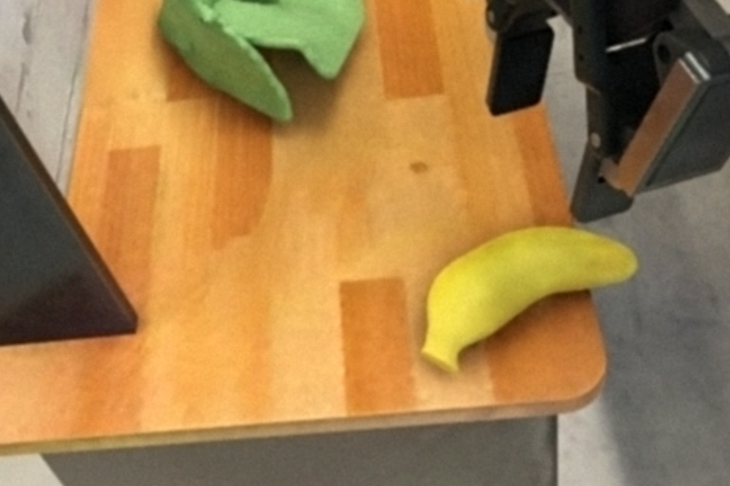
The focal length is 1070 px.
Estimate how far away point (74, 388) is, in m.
0.481
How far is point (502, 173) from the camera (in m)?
0.508
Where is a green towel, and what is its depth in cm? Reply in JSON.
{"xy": [215, 8], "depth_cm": 53.7}
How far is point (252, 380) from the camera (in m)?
0.463
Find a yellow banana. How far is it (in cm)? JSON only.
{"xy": [466, 282], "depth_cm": 43.9}
